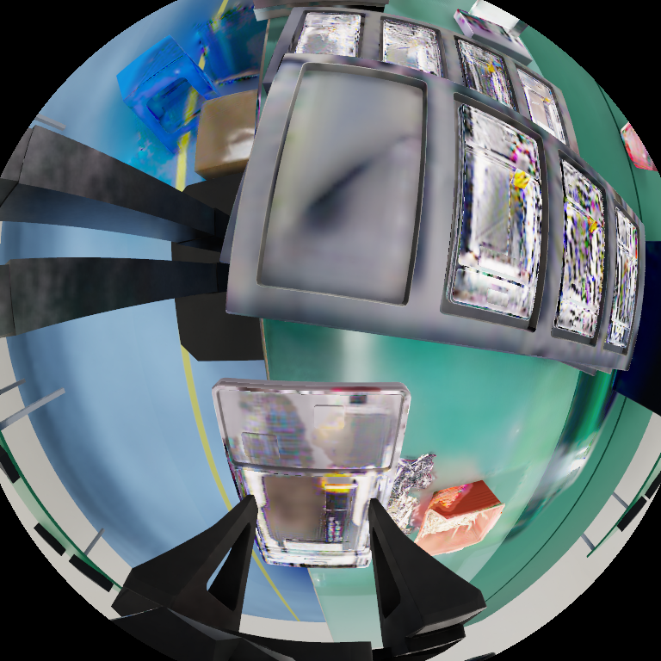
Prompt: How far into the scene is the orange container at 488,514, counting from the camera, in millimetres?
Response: I'd say 270 mm.

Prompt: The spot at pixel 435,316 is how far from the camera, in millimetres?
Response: Somewhere near 139 mm.

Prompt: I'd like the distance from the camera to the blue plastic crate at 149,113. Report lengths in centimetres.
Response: 52 cm from the camera.

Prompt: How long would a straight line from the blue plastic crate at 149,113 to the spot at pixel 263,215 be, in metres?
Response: ~1.09 m

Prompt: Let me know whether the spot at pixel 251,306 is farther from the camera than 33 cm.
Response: No.

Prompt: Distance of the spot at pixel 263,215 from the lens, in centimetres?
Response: 13 cm.

